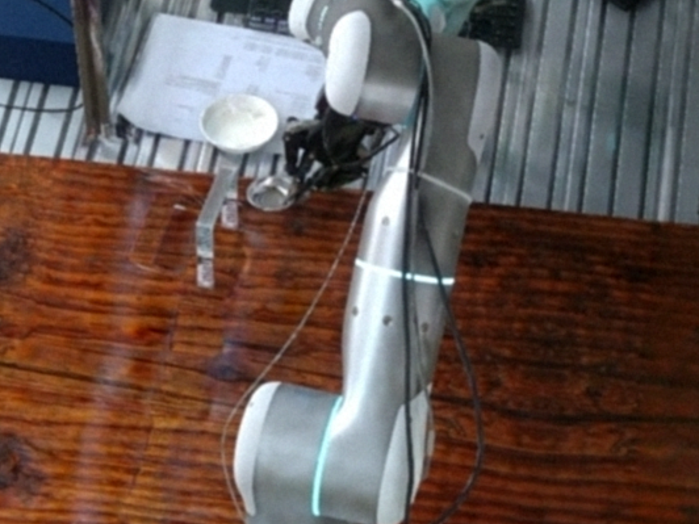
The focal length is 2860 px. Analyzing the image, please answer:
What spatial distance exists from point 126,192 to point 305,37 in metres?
0.545

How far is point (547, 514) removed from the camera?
3368 mm

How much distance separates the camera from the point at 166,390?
3.476 metres

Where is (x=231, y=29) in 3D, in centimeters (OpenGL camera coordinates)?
(-16.0, 31.6, -387.8)

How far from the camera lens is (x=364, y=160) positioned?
337.3cm

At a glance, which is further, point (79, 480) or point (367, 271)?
point (79, 480)

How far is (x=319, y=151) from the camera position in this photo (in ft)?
11.556

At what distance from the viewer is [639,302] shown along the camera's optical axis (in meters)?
3.582

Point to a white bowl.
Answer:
(226, 128)

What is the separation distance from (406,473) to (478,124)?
0.358 m

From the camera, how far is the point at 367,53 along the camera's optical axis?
284.0 centimetres

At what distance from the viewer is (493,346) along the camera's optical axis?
3.532 m

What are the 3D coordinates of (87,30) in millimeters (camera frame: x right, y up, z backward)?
(-330, 291, -3597)

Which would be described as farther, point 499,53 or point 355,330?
point 499,53

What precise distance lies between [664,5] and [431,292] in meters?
1.201

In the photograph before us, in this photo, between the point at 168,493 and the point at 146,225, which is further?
the point at 146,225

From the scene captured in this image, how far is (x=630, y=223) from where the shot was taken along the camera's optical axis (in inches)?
144.38

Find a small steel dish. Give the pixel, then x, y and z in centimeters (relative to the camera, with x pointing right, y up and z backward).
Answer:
[275,189], at (-9.5, 9.2, -363.7)

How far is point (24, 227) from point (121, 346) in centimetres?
23.3
